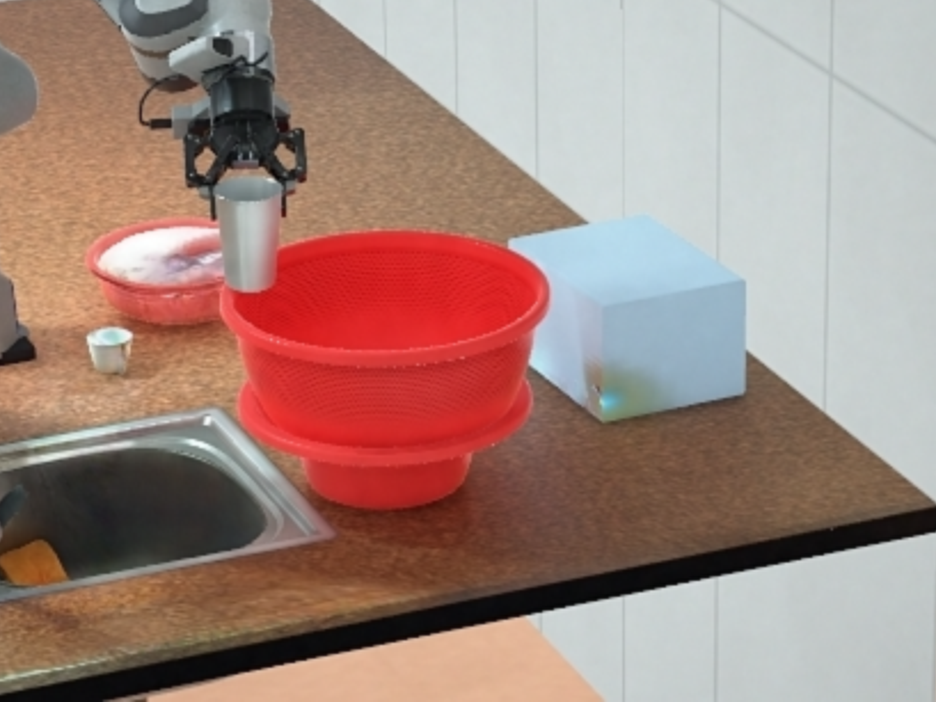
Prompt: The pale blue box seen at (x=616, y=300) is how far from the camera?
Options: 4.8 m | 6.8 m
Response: 4.8 m

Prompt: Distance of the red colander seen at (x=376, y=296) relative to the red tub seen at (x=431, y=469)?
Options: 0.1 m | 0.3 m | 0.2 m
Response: 0.3 m

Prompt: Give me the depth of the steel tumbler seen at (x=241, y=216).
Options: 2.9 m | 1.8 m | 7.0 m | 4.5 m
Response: 4.5 m

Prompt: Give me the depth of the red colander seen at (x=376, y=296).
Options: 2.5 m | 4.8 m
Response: 4.8 m

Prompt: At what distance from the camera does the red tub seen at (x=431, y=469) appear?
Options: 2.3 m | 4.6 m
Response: 4.6 m

